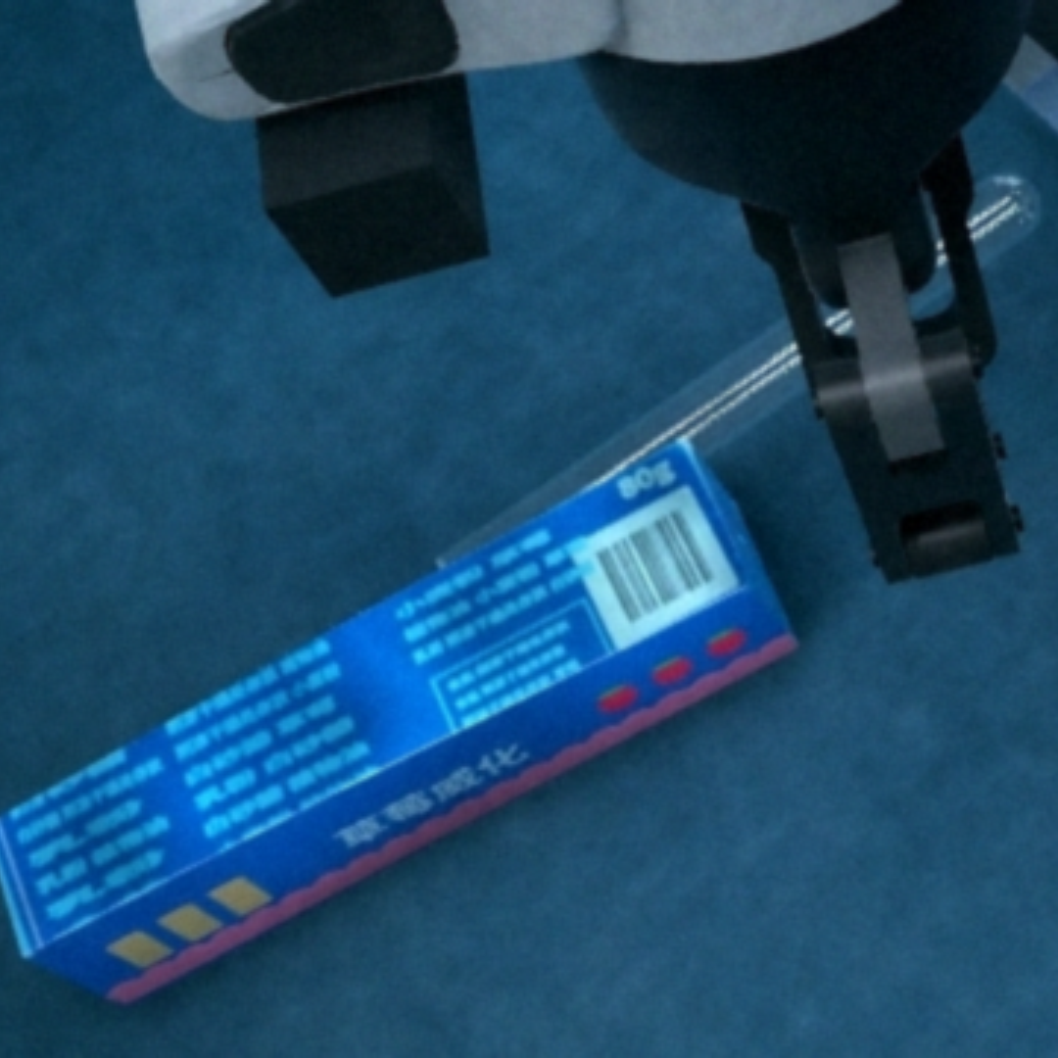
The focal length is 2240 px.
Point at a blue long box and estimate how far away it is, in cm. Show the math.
Location: (427, 753)
Endpoints: (15, 933), (749, 537)
Size in the image = sqrt((749 - 15)^2 + (933 - 537)^2) = 834 px
Actual size ≈ 21.2 cm
Distance from the camera = focal length * actual size / size in the image = 2240 * 21.2 / 834 = 56.9 cm
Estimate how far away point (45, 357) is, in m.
0.697
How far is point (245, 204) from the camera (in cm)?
70.2
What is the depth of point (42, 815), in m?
0.579
